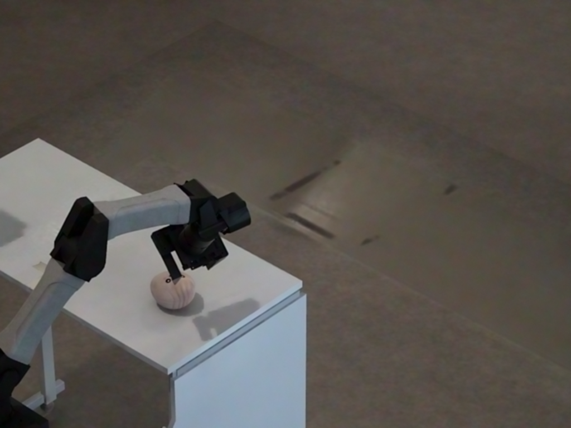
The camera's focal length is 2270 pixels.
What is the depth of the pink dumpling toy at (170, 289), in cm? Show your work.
True size ≈ 9.1 cm
Endpoints: (150, 289), (195, 291)
Size in pixels = √((195 − 150)² + (291 − 289)²) = 45 px
Depth = focal length × true size / size in pixels = 2270 × 9.1 / 45 = 459.0 cm
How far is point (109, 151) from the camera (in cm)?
640.9
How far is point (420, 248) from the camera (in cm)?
602.5
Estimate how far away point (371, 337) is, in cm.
570.8
